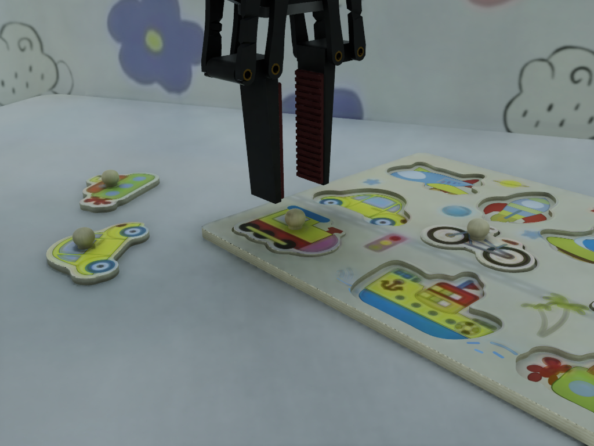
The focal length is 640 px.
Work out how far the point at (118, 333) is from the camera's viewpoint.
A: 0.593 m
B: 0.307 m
B: 0.307 m
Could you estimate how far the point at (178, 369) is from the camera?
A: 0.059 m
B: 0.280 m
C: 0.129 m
B: 0.280 m
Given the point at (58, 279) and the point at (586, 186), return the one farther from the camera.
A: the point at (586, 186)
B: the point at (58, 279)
A: the point at (586, 186)
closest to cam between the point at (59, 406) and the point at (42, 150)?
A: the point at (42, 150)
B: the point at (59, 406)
B: the point at (59, 406)
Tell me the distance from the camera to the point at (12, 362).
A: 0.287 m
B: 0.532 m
A: 0.287 m
